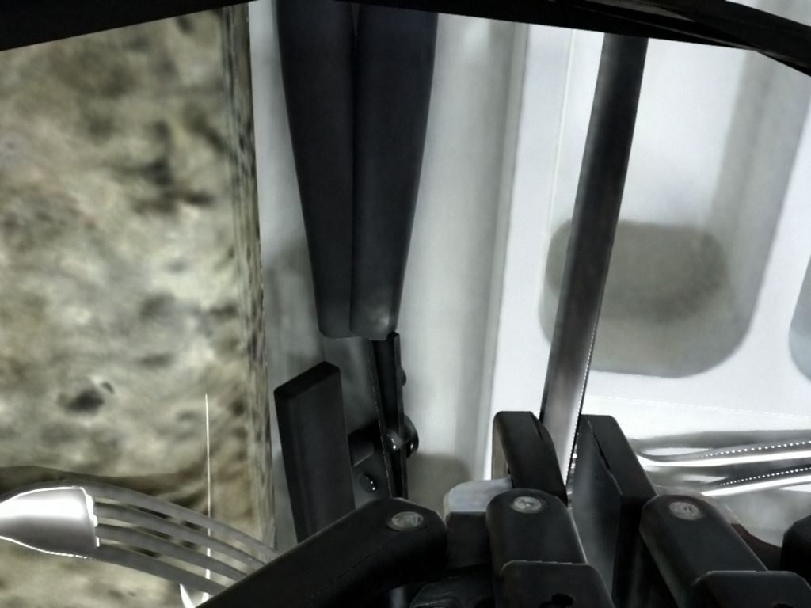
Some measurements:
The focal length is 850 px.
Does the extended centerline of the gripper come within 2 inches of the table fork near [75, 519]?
no
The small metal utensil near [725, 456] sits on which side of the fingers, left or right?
right
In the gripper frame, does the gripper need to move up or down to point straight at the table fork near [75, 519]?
down
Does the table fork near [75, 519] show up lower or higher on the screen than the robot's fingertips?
lower
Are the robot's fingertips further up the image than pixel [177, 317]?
no
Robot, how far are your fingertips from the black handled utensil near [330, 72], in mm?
118 millimeters
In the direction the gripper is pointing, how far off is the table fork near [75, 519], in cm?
1.1 centimeters
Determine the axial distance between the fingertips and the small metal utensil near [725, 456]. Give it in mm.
103 millimeters
